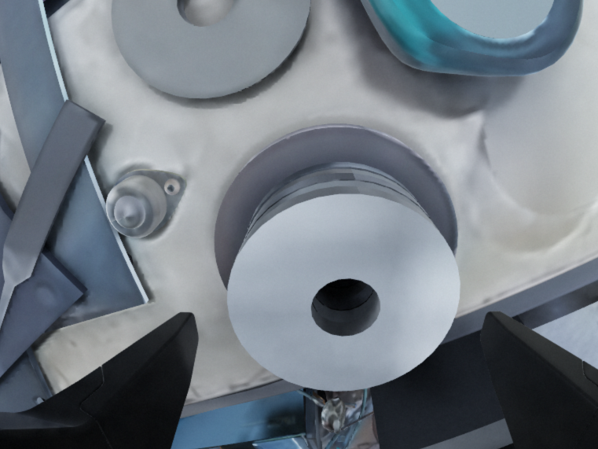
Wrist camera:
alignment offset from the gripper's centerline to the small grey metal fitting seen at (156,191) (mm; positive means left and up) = +71, +27
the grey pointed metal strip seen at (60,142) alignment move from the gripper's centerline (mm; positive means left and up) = +112, +53
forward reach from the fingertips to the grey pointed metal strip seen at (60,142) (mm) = 48
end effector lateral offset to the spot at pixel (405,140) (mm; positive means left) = -27
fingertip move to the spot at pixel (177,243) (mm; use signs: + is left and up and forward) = +69, +1, +59
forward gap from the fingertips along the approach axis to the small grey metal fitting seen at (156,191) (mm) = 52
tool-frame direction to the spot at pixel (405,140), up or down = up
